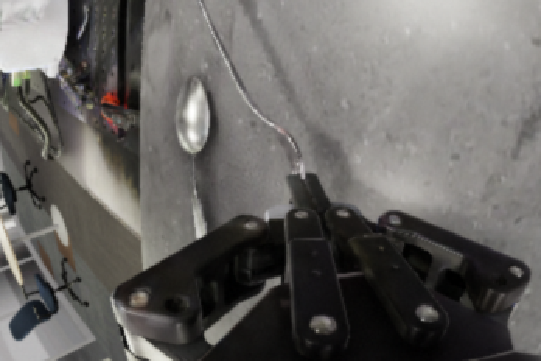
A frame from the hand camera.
The silver spoon lies ahead of the gripper tips, along the gripper axis, by 8 cm.
The lateral move that lines the hand up with the silver spoon is 6 cm to the left.
